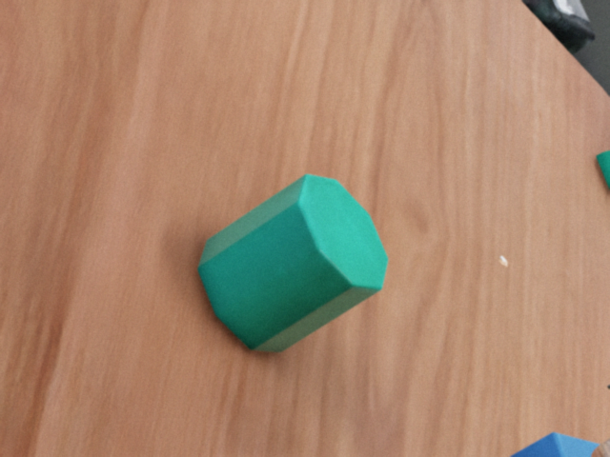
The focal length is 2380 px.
For a 0.1 m opening, is the green octagonal block at (315,264) narrow enough? -> yes
Report the depth value at the green octagonal block at (315,264). Use a full sentence. -> The estimated depth of the green octagonal block at (315,264) from the camera is 0.666 m.
